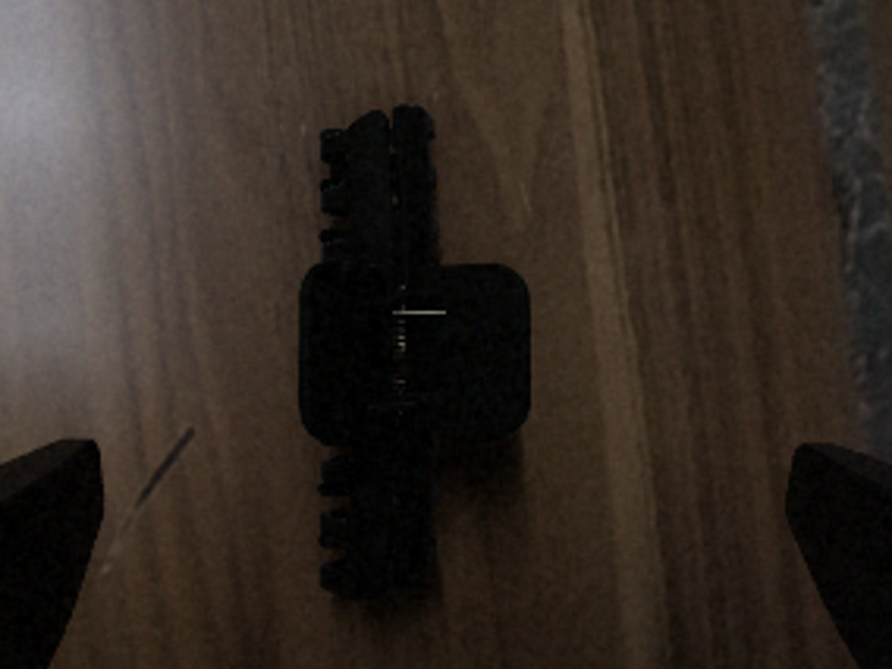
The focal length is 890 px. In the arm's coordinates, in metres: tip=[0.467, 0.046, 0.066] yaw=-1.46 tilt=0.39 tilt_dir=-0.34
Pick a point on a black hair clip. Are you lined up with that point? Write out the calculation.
Black hair clip: pixel (378, 356)
Where the gripper would land: (364, 431)
Error right in the image ~ 0.004 m
Error up in the image ~ 0.015 m
Image right, in the arm's axes = (cos(yaw), sin(yaw)) = (cos(-1.46), sin(-1.46)) = (0.111, -0.994)
Image up, in the arm's axes = (-sin(yaw), cos(yaw)) = (0.994, 0.111)
Move = error right * image right + error up * image up = 0.004 * (0.111, -0.994) + 0.015 * (0.994, 0.111) = (0.015, -0.002) m
Goal = tip + move = (0.467, 0.046) + (0.015, -0.002) = (0.482, 0.044) m
Distance to move = sqrt(0.015**2 + (-0.002)**2) = 0.015 m
Lined up (within 0.02 m)? 0.015 < 0.02, so yes
